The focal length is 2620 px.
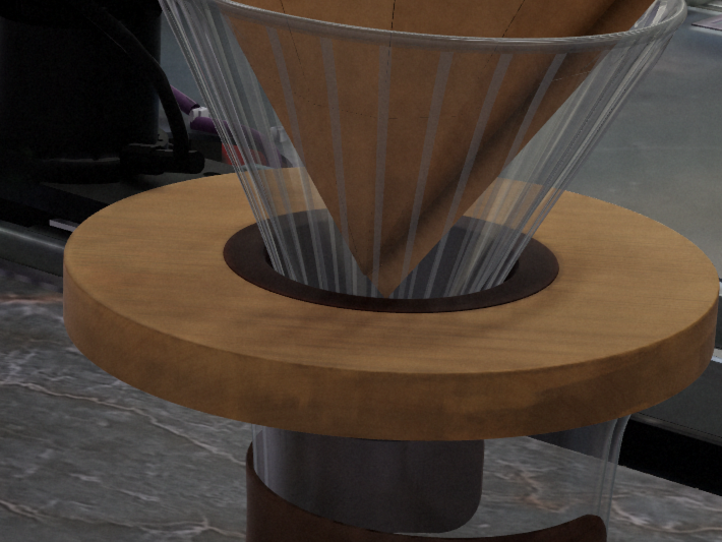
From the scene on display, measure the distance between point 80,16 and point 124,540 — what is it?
0.966ft

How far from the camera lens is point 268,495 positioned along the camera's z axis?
475 mm

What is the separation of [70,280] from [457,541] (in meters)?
0.08

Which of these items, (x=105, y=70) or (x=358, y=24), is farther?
(x=105, y=70)

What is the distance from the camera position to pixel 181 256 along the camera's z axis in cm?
47.7

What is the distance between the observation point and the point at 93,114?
95.2 centimetres

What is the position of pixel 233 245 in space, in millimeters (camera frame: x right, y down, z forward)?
(-24, -5, 484)

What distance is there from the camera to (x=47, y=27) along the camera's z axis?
94.2 cm

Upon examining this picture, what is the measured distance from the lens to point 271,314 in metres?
0.45

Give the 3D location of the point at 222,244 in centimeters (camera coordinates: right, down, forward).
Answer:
(-2.6, -0.5, 48.5)

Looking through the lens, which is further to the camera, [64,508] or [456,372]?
[64,508]

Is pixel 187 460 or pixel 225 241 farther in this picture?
pixel 187 460

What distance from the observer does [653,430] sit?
800 millimetres

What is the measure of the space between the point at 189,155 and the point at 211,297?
0.49 meters

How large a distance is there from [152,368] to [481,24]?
0.271 feet

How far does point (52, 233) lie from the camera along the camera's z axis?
954 millimetres

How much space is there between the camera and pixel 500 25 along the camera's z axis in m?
0.46
